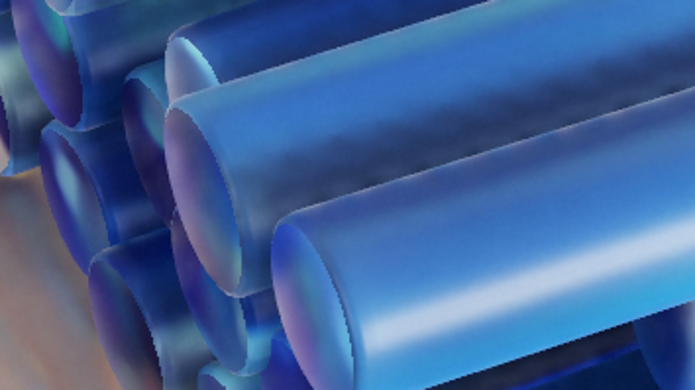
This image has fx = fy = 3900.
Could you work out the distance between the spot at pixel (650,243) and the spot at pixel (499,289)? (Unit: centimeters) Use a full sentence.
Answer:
The real-world distance between the spot at pixel (650,243) and the spot at pixel (499,289) is approximately 1.8 centimeters.
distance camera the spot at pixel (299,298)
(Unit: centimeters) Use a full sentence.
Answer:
In this image, the depth of the spot at pixel (299,298) is roughly 42.7 centimeters.
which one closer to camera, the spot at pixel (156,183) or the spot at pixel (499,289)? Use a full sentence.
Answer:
Of the spot at pixel (499,289) and the spot at pixel (156,183), the one nearer the lens is the spot at pixel (499,289).
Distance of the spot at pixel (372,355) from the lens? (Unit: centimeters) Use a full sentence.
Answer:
The camera depth at the spot at pixel (372,355) is 41.6 centimeters.
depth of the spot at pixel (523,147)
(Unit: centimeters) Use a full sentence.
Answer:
In this image, the depth of the spot at pixel (523,147) is roughly 43.0 centimeters.
